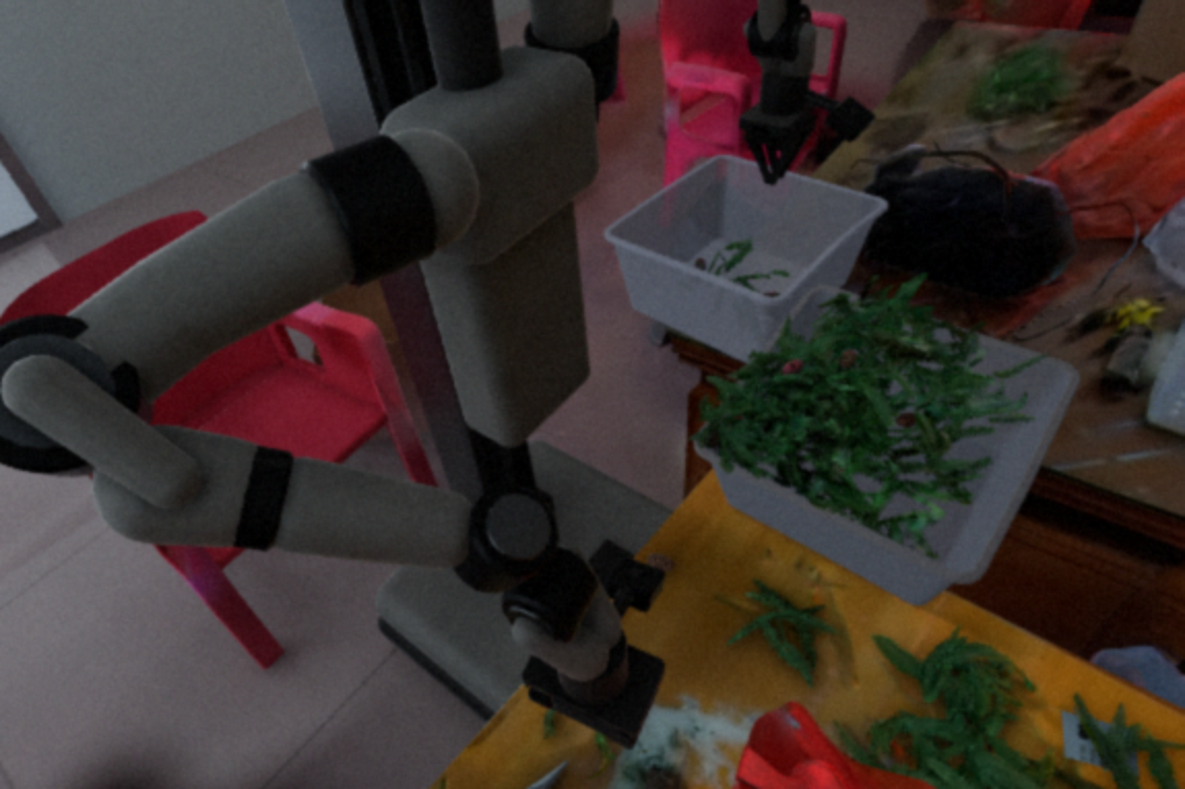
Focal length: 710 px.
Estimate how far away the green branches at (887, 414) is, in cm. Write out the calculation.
Actual span ≈ 25.3 cm
Edges: (778, 339), (978, 476)
Apparent span = sqrt((978 - 778)^2 + (476 - 339)^2) = 242 px
Depth = focal length * actual span / apparent span = 710 * 25.3 / 242 = 74.2 cm
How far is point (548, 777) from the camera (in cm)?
70.2
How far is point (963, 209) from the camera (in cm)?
106.8
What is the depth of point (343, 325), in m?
1.292
